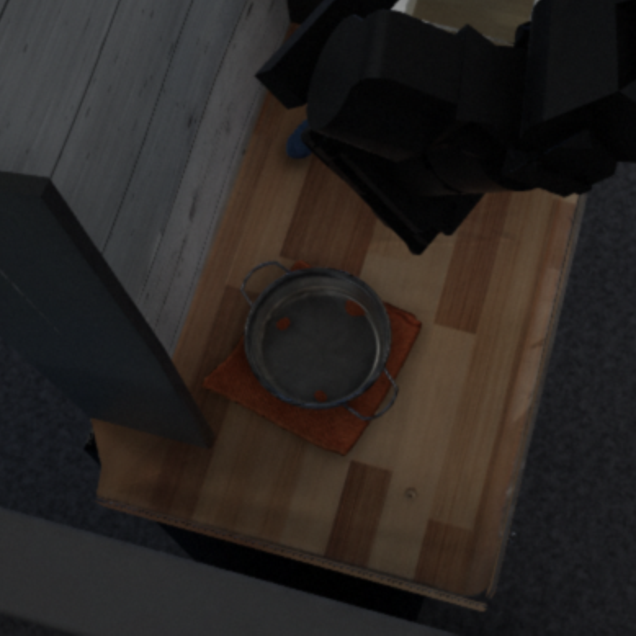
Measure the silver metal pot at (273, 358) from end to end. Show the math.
Physical span ≈ 9.8 cm
Edge pixels: (243, 333), (390, 349)
Span in the image = sqrt((390 - 243)^2 + (349 - 333)^2) = 148 px
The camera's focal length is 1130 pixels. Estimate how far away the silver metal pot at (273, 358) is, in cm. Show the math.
Depth = focal length * physical span / span in the image = 1130 * 9.8 / 148 = 74.8 cm
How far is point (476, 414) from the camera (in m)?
0.78
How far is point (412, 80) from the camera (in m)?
0.50
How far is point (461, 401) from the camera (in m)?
0.78
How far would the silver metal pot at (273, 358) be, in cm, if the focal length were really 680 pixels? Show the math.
Depth = focal length * physical span / span in the image = 680 * 9.8 / 148 = 45.0 cm
